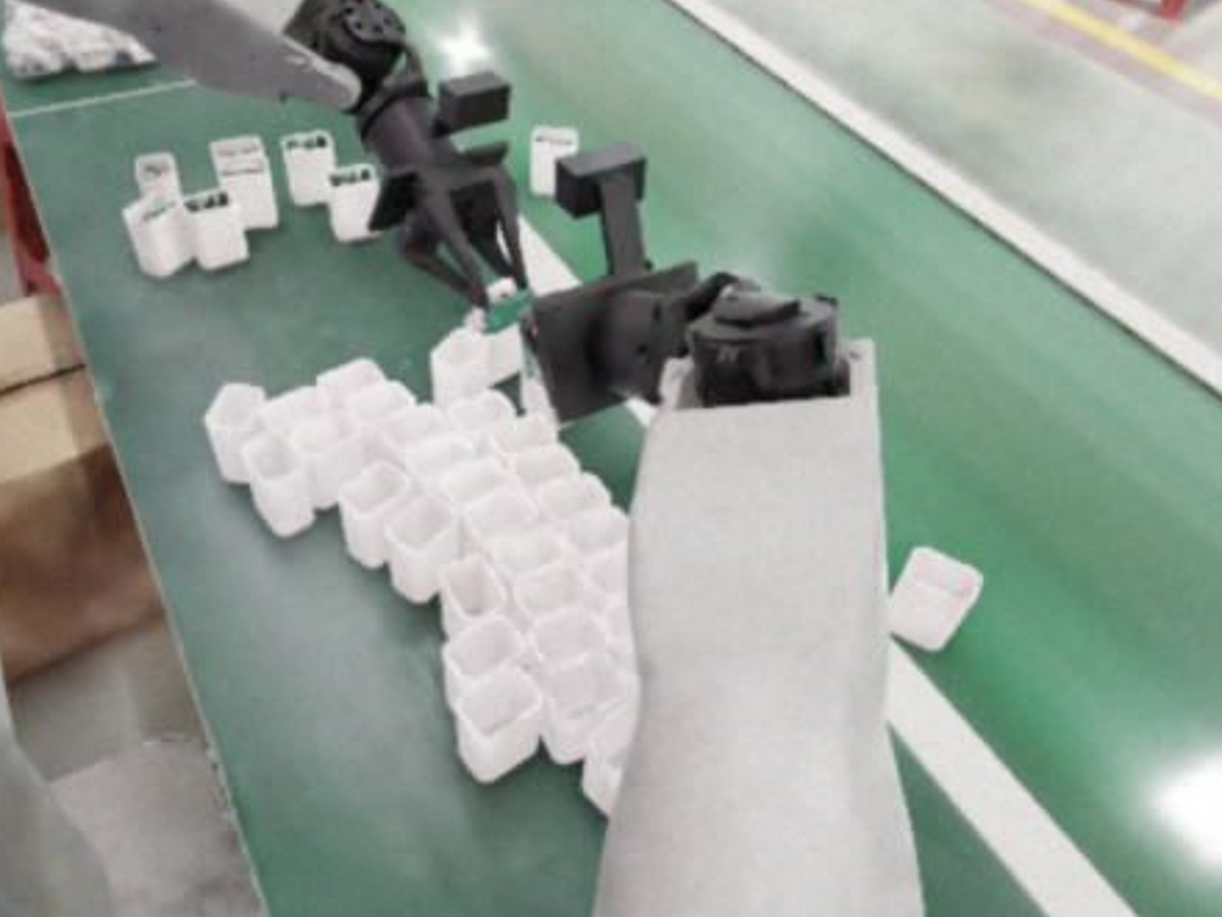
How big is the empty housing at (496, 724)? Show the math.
Actual size ≈ 5.6 cm
Opposite edges: (458, 750), (541, 695)
Size in the image = √((541 − 458)² + (750 − 695)²) = 100 px
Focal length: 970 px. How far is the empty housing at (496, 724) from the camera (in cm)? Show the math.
Depth = focal length × actual size / size in the image = 970 × 5.6 / 100 = 54.3 cm
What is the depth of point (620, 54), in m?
1.143
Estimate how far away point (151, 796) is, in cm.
103.6
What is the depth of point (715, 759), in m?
0.298
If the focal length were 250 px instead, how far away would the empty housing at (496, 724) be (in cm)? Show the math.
Depth = focal length × actual size / size in the image = 250 × 5.6 / 100 = 14.0 cm
